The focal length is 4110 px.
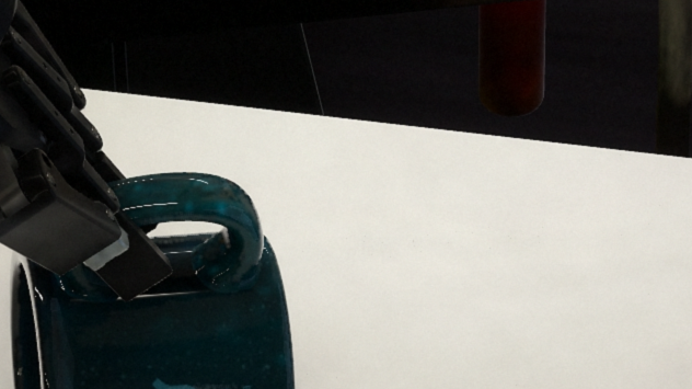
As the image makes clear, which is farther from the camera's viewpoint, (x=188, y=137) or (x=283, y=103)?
(x=283, y=103)

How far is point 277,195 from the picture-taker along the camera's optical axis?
5.543ft

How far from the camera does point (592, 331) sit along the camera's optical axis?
161.5 cm

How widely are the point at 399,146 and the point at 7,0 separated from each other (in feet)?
1.187

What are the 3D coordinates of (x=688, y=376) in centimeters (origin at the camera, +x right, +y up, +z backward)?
(13.3, -7.0, -159.2)

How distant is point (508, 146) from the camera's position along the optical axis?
1715mm

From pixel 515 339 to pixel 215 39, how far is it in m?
1.124

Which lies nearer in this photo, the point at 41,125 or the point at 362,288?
the point at 41,125

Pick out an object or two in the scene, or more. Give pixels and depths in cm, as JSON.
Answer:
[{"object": "dark teal mug", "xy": [207, 340], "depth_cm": 147.1}]

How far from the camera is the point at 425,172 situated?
1701 mm

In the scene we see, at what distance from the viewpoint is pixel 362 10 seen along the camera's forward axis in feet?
6.249

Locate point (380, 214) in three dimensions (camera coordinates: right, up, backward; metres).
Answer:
(0.014, -0.008, -1.679)

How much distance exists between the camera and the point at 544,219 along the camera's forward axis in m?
1.674

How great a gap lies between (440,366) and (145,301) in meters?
0.169

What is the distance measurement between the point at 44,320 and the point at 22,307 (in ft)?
0.264

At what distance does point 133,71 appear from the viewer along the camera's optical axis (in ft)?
8.818

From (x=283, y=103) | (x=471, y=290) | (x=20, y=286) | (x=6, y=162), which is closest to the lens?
(x=6, y=162)

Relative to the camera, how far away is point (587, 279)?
1.642 meters
